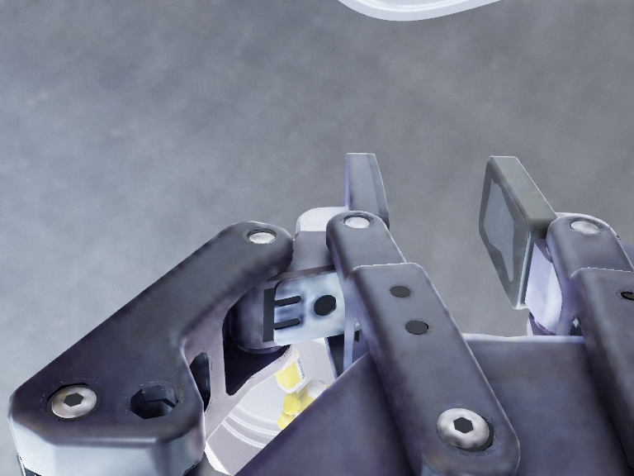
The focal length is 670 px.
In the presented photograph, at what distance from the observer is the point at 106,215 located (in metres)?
0.337

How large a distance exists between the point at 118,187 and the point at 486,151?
0.179 metres

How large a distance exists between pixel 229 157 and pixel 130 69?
60 mm

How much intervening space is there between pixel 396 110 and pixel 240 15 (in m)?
0.082

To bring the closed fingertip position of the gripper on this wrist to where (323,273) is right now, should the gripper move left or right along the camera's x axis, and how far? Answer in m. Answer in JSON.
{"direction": "left", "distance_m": 0.027}

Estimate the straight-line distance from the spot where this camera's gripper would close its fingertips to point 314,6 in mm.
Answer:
151

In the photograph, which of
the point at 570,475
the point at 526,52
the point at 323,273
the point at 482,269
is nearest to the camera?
the point at 570,475

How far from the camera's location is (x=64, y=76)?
0.998 ft

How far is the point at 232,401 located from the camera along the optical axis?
0.117 m

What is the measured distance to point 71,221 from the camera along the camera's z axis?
0.338 meters

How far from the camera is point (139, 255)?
0.348 metres

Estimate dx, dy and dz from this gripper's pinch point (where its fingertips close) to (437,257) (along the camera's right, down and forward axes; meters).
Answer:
(0.035, 0.022, 0.178)

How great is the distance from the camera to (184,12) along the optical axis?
29.2 centimetres

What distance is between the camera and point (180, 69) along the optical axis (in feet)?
0.995

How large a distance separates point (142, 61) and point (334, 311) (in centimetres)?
21.4

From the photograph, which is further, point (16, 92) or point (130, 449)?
point (16, 92)

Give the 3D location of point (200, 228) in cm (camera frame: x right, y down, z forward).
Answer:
(-5.9, -0.5, 34.1)

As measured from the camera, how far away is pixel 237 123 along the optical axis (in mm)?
315

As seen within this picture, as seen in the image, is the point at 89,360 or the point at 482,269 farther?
the point at 482,269

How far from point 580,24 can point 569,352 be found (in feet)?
0.788

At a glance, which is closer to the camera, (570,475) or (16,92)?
(570,475)

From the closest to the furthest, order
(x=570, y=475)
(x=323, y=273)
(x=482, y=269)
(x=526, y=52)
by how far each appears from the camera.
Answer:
(x=570, y=475), (x=323, y=273), (x=526, y=52), (x=482, y=269)

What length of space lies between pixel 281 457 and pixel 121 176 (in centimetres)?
27.0

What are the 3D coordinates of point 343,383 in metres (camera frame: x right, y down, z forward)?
(0.004, 0.020, 0.091)

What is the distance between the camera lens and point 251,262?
0.112m

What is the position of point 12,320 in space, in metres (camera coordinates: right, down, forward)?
(-0.165, 0.044, 0.366)

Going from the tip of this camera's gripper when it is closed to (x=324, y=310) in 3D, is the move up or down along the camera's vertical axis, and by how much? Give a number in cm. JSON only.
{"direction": "down", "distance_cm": 2.6}
